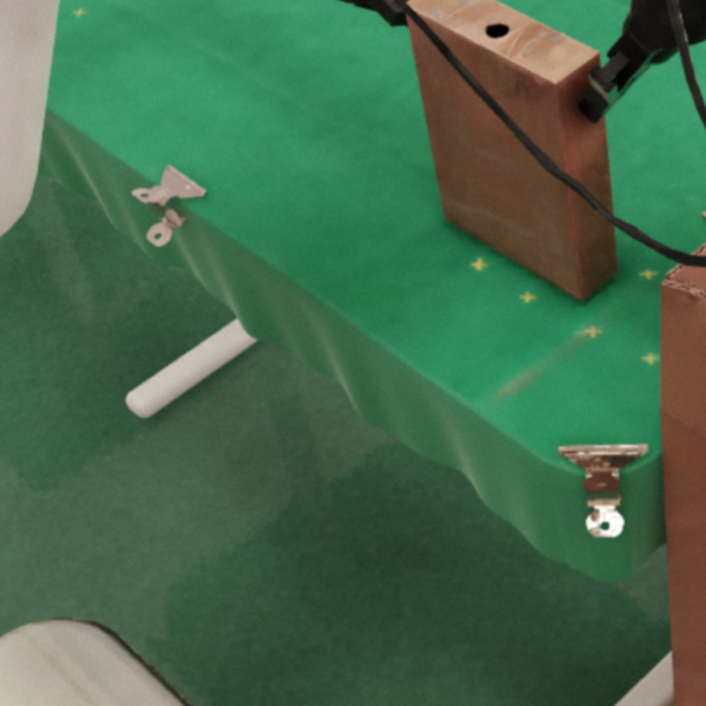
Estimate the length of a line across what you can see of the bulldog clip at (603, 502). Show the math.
True size ≈ 7.5 cm
Endpoints: (603, 444), (603, 536)
Size in pixels = 536 - 444 = 92 px
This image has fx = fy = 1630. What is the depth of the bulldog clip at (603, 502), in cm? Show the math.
Distance from the camera = focal length * true size / size in pixels = 1630 * 7.5 / 92 = 132.9 cm
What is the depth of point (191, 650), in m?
2.096
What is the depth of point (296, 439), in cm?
234.1
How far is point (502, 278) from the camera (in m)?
1.482
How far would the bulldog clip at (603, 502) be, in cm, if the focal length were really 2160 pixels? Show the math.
Distance from the camera = focal length * true size / size in pixels = 2160 * 7.5 / 92 = 176.1 cm
